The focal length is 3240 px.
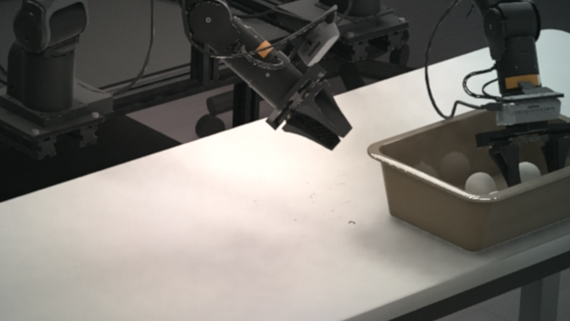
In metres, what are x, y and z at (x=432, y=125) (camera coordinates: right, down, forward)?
(0.198, -0.047, 4.363)

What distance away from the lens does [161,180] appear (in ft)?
14.39

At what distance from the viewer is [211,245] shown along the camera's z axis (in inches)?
165.29

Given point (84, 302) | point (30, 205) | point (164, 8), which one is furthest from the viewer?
point (164, 8)

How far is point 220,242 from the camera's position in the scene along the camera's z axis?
13.810 ft

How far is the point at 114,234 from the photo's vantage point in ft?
13.84

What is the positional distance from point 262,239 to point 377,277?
17.9cm

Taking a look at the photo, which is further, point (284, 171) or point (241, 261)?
point (284, 171)

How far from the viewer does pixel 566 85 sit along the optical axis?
187.85 inches

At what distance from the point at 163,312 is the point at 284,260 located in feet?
0.73

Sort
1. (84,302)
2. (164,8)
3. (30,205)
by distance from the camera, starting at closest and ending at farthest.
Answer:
(84,302) < (30,205) < (164,8)

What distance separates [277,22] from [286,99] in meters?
0.72

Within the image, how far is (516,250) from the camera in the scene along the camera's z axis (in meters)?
4.23

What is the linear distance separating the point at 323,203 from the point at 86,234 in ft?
1.10

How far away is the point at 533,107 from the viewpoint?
4.25 m

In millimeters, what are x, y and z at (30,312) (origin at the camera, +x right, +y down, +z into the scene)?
(-314, 188, 3993)

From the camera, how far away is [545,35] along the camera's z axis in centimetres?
495.9

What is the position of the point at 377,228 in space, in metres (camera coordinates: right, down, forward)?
(0.122, 0.089, 4.273)

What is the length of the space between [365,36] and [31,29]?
24.86 inches

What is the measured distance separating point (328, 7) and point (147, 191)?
620 millimetres

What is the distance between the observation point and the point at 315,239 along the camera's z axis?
4.23 metres

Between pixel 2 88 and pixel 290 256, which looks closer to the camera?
pixel 290 256

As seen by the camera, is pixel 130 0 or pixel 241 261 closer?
pixel 241 261
